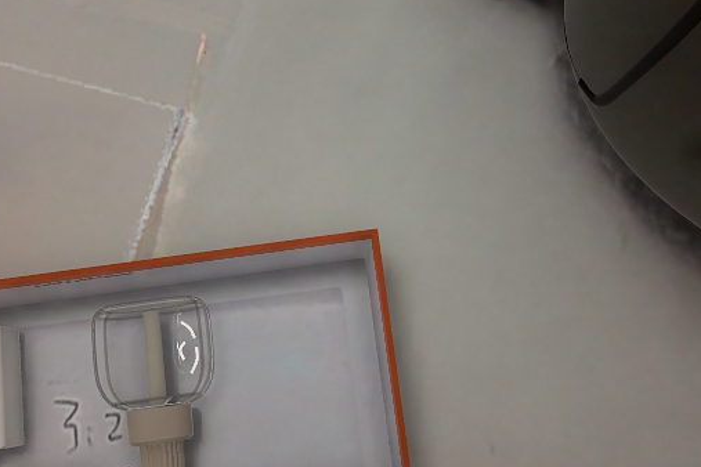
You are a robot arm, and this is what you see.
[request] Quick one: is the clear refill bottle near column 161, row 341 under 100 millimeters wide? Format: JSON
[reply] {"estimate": true}
